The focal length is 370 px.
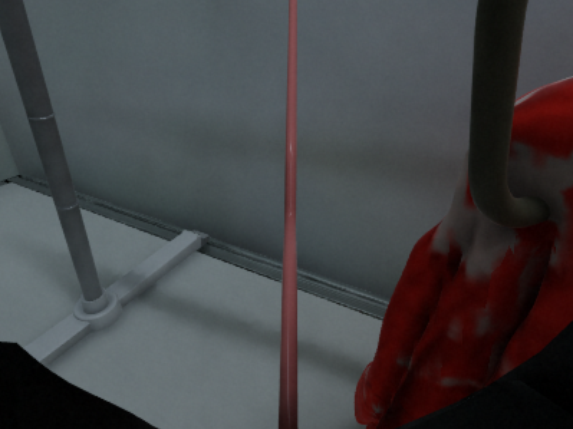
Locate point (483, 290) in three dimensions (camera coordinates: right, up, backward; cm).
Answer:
(5.9, -2.3, -11.3)

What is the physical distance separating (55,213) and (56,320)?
30.4cm

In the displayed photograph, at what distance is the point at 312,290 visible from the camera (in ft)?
1.716

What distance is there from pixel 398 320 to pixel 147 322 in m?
0.376

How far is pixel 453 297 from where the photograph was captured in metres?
0.122

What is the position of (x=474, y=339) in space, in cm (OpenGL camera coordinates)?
(6.2, -4.1, -12.4)

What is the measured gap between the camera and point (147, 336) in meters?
0.427

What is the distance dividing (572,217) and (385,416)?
0.423 ft

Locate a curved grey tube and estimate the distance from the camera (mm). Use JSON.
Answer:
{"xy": [488, 79], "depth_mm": 66}

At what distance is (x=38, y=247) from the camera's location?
581 mm

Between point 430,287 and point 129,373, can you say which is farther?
point 129,373

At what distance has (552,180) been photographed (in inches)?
3.47

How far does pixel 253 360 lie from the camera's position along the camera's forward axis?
1.311 feet

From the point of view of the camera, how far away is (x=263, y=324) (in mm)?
444

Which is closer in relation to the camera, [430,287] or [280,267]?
[430,287]

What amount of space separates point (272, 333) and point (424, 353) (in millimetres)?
315

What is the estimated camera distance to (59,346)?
395 millimetres

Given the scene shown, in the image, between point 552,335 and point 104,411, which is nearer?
point 104,411
